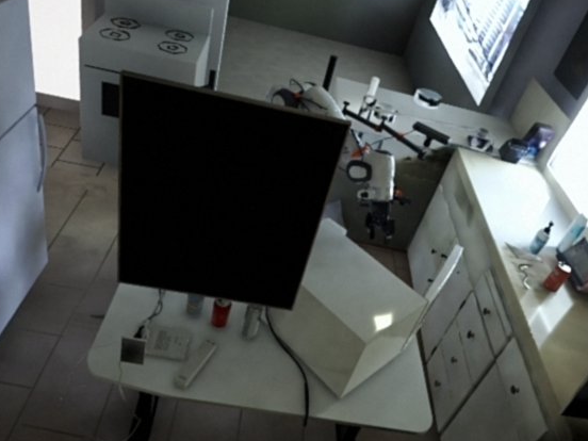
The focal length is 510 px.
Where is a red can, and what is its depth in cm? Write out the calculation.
Location: (565, 271)
Opposite edges: (548, 289), (567, 264)
Apparent span = √((567 − 548)² + (289 − 264)²) = 31 px
Actual span ≈ 13.3 cm
Depth = focal length × actual span / apparent span = 510 × 13.3 / 31 = 218.8 cm
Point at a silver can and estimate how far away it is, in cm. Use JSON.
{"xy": [251, 311], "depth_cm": 179.9}
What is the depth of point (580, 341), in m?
1.986
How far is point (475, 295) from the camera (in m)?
2.498
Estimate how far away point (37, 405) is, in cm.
227.9
